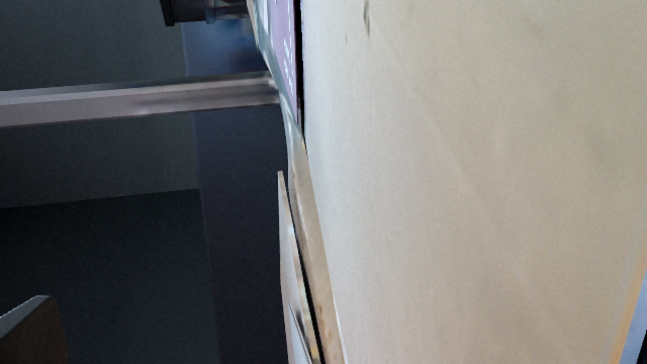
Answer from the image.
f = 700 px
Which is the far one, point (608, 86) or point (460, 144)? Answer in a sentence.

As for point (608, 86) and point (460, 144), the farther away is point (460, 144).

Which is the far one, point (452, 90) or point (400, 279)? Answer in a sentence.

As for point (452, 90) and point (400, 279), the farther away is point (400, 279).

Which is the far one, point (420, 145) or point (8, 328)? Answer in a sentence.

As for point (420, 145) and point (8, 328), the farther away is point (420, 145).

